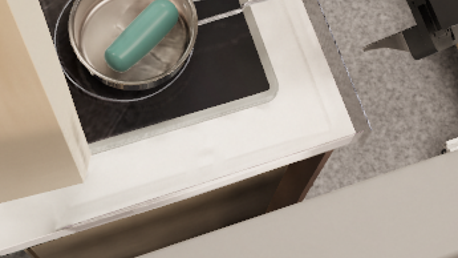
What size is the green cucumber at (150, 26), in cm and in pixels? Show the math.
Actual size ≈ 6.9 cm
Endpoints: (110, 67), (173, 4)
Apparent size = √((173 - 110)² + (67 - 4)²) = 89 px
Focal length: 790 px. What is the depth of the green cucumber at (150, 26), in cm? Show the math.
Depth = focal length × actual size / apparent size = 790 × 6.9 / 89 = 61.2 cm
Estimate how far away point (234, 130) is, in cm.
61.0
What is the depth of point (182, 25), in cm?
63.1
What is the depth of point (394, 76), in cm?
135.5
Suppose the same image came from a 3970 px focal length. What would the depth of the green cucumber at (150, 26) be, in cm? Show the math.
Depth = focal length × actual size / apparent size = 3970 × 6.9 / 89 = 307.8 cm
